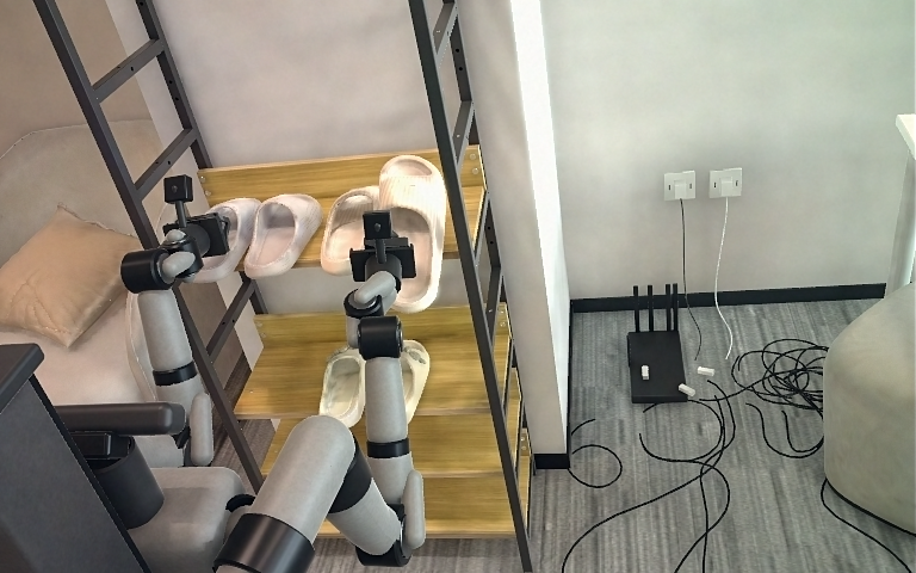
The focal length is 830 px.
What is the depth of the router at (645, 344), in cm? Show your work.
Real span: about 15.2 cm
Endpoints: (627, 346), (680, 342)
Apparent span = sqrt((680 - 627)^2 + (346 - 342)^2) = 53 px
Depth = focal length * real span / apparent span = 830 * 15.2 / 53 = 238.0 cm
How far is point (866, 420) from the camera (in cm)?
165.6
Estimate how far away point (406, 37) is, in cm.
151.5
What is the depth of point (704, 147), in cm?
226.0
